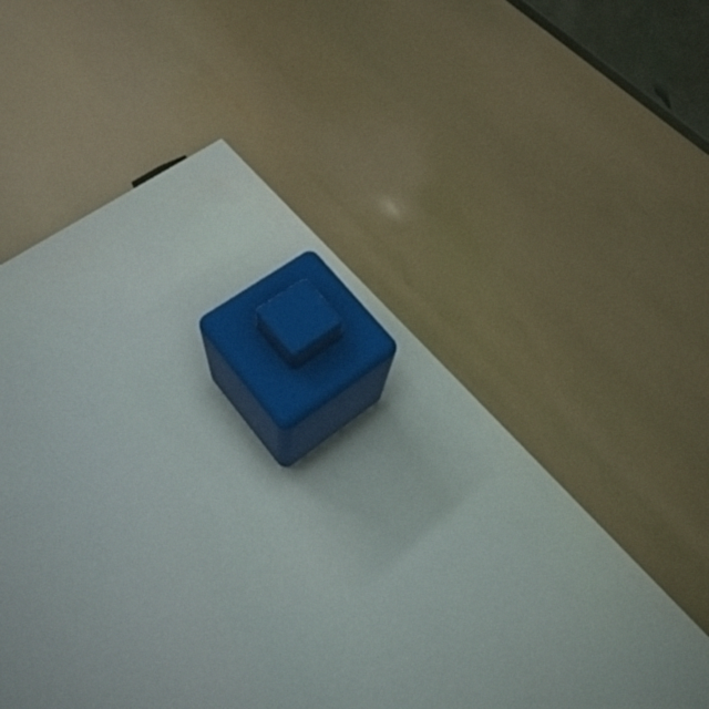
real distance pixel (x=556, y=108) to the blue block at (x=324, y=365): 19 centimetres
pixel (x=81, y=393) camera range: 23 centimetres
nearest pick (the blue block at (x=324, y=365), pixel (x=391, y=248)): the blue block at (x=324, y=365)
